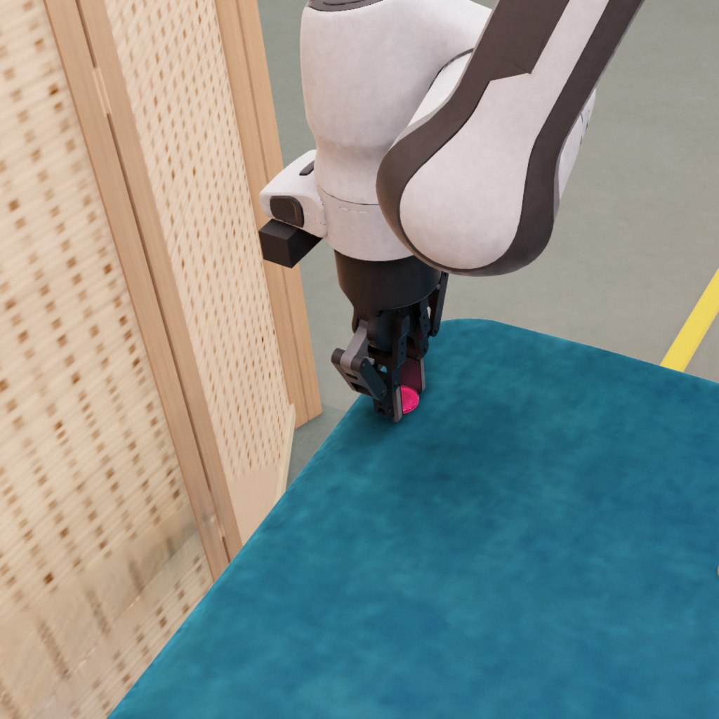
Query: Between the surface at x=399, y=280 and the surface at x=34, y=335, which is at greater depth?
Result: surface at x=34, y=335
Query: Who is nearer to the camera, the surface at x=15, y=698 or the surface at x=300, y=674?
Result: surface at x=300, y=674
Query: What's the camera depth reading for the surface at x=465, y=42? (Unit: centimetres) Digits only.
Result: 61.4
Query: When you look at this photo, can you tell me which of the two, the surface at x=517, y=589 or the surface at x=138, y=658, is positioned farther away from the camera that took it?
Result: surface at x=138, y=658
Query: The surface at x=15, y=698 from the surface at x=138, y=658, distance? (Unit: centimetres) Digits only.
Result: 19.3
